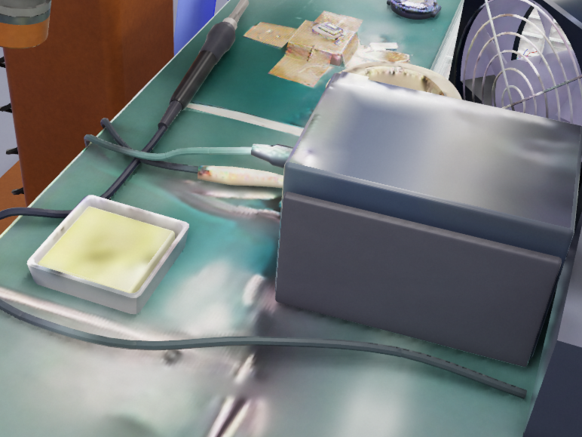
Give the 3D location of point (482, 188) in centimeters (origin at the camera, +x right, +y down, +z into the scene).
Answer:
(10.2, -1.6, 49.3)

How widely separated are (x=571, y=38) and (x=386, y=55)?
27.4 cm

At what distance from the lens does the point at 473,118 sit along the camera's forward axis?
1.790 feet

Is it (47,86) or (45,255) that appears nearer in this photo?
(45,255)

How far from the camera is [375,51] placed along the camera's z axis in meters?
0.805

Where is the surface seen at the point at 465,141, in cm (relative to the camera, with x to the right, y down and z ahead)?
(9.9, -4.4, 52.6)

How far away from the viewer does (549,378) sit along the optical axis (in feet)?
1.512

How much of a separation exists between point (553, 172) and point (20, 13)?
32.2 centimetres

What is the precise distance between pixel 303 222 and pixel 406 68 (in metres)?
0.209

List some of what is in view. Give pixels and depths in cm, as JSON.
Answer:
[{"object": "dark grey soldering station", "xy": [376, 209], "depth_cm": 49.8}, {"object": "sponge dish", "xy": [65, 281], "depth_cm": 54.7}, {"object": "grey-green cable", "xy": [219, 149], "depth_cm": 62.0}]

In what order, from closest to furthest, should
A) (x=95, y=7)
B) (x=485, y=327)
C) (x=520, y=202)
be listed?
(x=520, y=202) → (x=485, y=327) → (x=95, y=7)

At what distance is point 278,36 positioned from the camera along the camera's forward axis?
814 mm

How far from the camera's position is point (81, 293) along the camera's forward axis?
54.9cm

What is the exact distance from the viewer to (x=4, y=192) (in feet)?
4.615

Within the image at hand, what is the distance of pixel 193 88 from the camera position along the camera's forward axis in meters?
0.718

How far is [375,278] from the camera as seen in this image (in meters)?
0.522

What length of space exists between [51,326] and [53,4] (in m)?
0.474

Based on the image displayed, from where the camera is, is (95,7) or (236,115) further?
(95,7)
